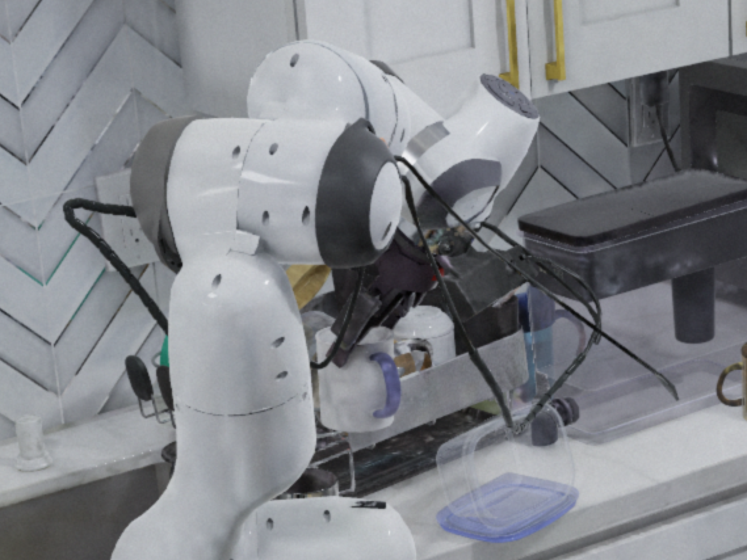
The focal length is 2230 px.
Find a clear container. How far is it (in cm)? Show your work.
Pixel: (474, 468)
Opposite edges: (445, 497), (568, 440)
Size in the image = √((568 - 445)² + (497 - 440)²) = 136 px
Physical size ≈ 15.2 cm
Distance from the camera = focal length × physical size / size in the image = 2230 × 15.2 / 136 = 249.2 cm
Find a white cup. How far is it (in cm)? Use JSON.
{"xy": [370, 379], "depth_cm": 230.7}
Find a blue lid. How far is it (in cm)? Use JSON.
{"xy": [516, 530], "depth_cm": 235.7}
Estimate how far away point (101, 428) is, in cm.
278.2
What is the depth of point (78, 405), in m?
2.80
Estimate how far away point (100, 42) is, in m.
2.68
